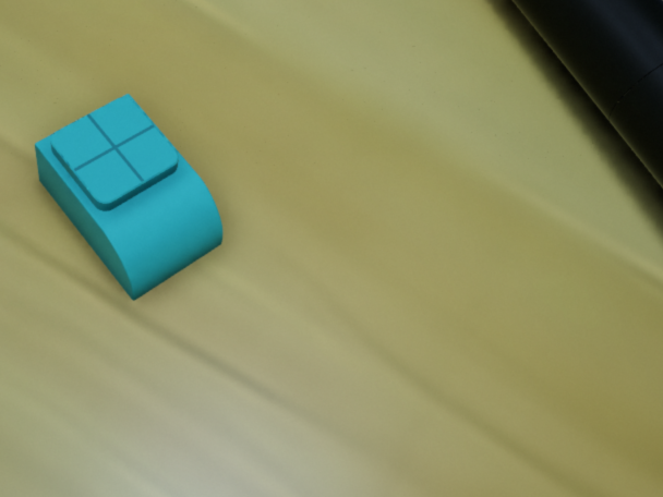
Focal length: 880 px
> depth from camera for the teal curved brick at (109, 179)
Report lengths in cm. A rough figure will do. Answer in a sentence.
By my estimate, the teal curved brick at (109, 179) is 23 centimetres from the camera.
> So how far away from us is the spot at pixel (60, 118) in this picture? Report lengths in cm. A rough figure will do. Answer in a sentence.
In camera coordinates, the spot at pixel (60, 118) has a depth of 26 centimetres.
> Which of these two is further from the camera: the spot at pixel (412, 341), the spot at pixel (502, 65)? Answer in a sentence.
In terms of distance to the camera, between the spot at pixel (412, 341) and the spot at pixel (502, 65) the larger belongs to the spot at pixel (502, 65).
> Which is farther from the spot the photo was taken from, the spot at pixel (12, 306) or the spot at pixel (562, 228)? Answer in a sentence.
In terms of distance to the camera, between the spot at pixel (12, 306) and the spot at pixel (562, 228) the larger belongs to the spot at pixel (562, 228).
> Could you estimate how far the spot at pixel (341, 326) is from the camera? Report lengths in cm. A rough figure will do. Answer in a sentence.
In camera coordinates, the spot at pixel (341, 326) has a depth of 25 centimetres.
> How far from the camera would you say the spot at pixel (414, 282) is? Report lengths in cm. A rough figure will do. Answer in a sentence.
The estimated depth of the spot at pixel (414, 282) from the camera is 26 centimetres.
